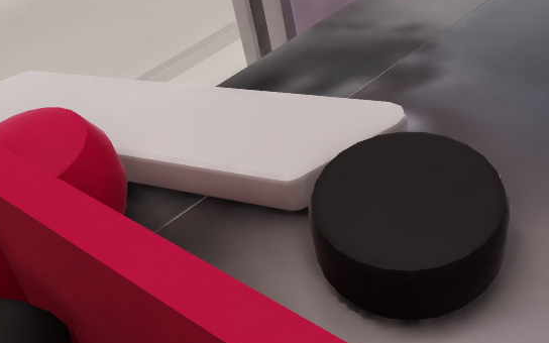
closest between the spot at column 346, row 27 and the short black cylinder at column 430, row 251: The short black cylinder at column 430, row 251.
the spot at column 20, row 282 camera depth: 4.3 in.
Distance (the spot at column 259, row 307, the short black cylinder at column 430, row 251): 2.8 in.
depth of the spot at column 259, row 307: 2.6 in.
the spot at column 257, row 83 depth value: 8.7 in.
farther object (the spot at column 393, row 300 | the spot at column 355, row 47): The spot at column 355, row 47.
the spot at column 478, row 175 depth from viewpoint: 5.6 in.
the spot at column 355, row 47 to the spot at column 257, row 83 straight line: 1.5 in.
